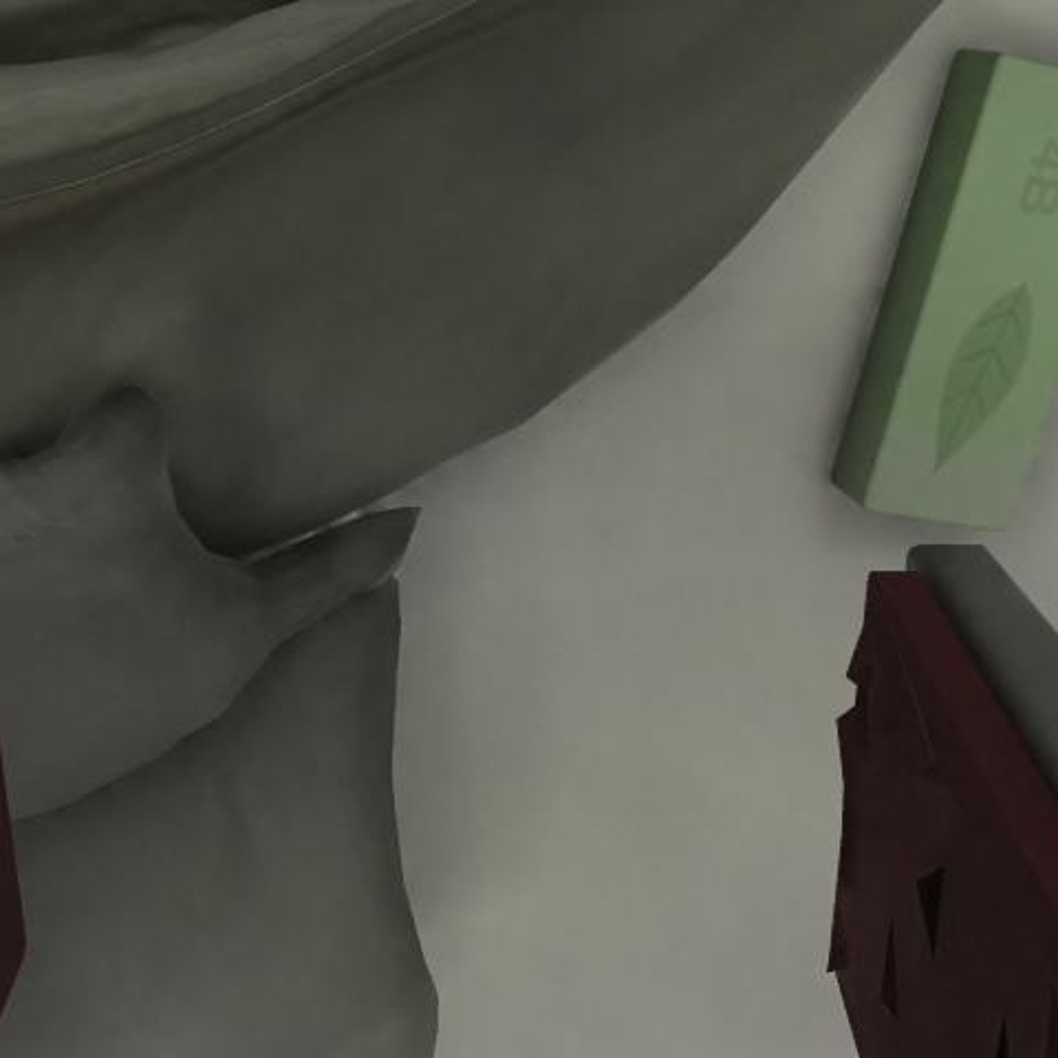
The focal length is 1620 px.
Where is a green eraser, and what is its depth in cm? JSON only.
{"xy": [1056, 186], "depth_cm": 18.7}
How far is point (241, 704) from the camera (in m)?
0.148
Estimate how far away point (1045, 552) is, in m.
0.217
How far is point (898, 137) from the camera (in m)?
0.193
